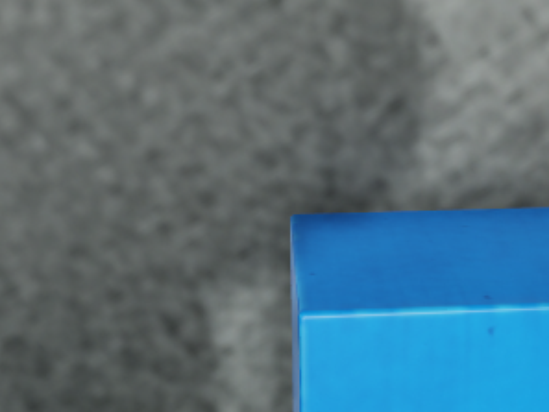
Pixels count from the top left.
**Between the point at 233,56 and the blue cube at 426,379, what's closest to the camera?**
The blue cube at 426,379.

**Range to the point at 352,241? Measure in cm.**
About 12.8 centimetres.

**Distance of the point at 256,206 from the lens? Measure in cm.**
About 13.8 centimetres.

